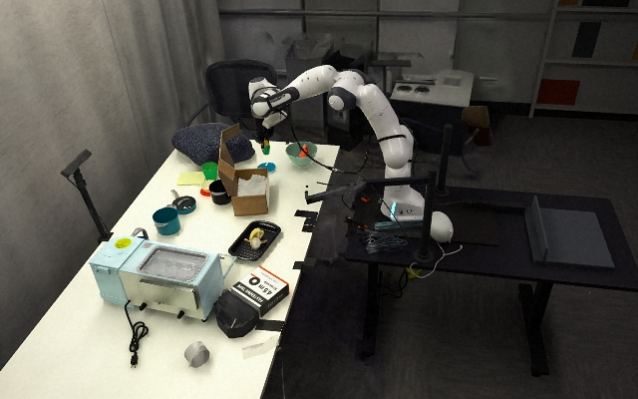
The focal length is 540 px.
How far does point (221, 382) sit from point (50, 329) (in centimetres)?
71.5

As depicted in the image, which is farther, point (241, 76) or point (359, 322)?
point (241, 76)

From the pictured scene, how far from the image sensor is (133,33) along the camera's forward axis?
2.939m

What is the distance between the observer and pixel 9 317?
7.217 feet

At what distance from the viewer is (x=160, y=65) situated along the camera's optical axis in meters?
3.281

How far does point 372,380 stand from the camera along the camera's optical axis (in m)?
2.649

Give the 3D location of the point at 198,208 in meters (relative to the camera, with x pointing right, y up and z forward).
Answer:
(-0.572, -0.045, 2.553)

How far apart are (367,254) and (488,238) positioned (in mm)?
543

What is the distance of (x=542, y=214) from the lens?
2459 mm

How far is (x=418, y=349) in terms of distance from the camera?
9.149 feet

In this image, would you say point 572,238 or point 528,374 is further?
point 528,374

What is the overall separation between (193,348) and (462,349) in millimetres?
1542

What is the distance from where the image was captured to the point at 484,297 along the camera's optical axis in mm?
3061

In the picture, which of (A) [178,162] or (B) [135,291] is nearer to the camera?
(B) [135,291]

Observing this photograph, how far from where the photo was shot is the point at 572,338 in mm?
2810

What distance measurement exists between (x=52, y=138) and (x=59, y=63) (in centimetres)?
33.2

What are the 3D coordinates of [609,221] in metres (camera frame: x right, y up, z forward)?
(1.323, -0.102, 2.442)
